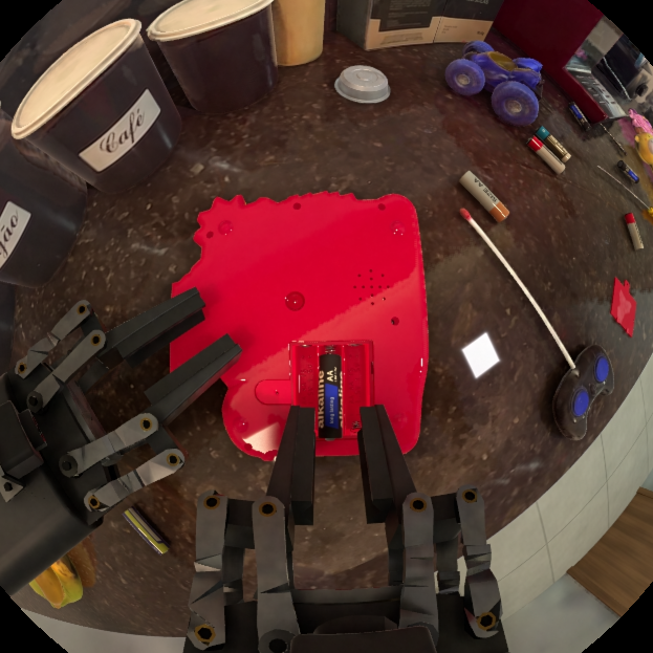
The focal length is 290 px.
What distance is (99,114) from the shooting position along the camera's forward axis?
113 mm

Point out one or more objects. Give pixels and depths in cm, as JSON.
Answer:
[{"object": "battery", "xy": [470, 181], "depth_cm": 19.4}, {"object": "blue toy car", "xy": [526, 83], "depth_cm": 16.5}, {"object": "dark canister", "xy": [224, 61], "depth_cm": 14.8}]

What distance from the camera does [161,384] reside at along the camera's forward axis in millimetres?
121

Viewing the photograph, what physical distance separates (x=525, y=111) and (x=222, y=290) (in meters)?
0.333

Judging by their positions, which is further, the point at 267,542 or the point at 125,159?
the point at 125,159

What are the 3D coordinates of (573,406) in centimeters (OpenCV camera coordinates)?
(20.4, 6.6, 16.8)

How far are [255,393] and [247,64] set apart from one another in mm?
258

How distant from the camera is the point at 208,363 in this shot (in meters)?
0.134

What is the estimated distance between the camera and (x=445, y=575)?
0.074 m

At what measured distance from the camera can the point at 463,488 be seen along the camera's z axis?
84 mm

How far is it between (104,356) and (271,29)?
27.9 centimetres

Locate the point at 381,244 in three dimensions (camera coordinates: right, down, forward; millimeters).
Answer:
(34, -50, 170)

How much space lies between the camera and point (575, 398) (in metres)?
0.168

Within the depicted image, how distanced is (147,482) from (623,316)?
0.430 m

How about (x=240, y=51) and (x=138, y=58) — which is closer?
(x=138, y=58)

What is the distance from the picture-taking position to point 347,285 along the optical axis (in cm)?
16.7

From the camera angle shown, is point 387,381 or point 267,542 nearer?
point 267,542

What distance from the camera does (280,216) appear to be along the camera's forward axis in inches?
6.71
